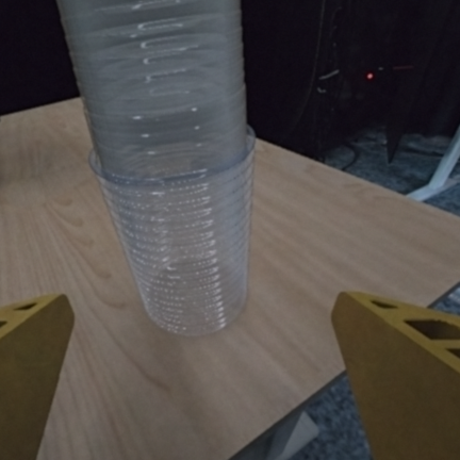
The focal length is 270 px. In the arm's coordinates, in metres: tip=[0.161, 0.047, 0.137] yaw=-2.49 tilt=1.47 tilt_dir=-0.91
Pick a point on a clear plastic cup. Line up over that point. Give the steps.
Clear plastic cup: pixel (127, 35)
Where the gripper would land: (209, 379)
Offset right in the image ≈ -0.011 m
Offset up in the image ≈ 0.030 m
Image right, in the arm's axes = (cos(yaw), sin(yaw)) = (cos(-2.49), sin(-2.49)) = (-0.795, -0.606)
Image up, in the arm's axes = (-sin(yaw), cos(yaw)) = (0.606, -0.795)
Move = offset right · image right + offset up · image up = -0.011 · (-0.795, -0.606) + 0.030 · (0.606, -0.795) = (0.027, -0.017) m
Goal = tip + move = (0.161, 0.047) + (0.027, -0.017) = (0.188, 0.030) m
Length of the move = √(0.027² + (-0.017)²) = 0.032 m
Lined up before the move (within 0.02 m)? 0.032 ≥ 0.02, so no
